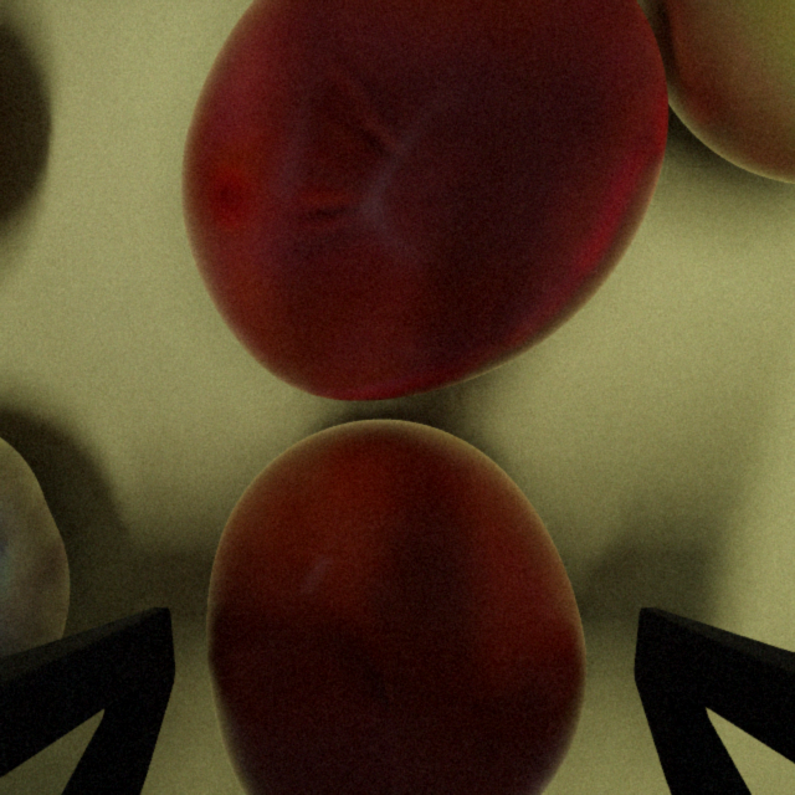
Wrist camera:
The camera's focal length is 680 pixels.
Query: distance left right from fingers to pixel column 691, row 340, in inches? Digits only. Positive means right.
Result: +2.4
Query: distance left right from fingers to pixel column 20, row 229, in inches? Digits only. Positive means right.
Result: -3.1
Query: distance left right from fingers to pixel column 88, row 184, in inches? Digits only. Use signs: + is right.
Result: -2.5
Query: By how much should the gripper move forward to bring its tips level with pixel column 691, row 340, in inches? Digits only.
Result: 1.4
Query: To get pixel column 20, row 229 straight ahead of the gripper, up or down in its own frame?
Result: up
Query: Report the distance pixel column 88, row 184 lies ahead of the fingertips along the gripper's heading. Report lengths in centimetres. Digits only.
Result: 3.5
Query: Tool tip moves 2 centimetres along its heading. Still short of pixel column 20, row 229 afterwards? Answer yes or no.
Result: Yes
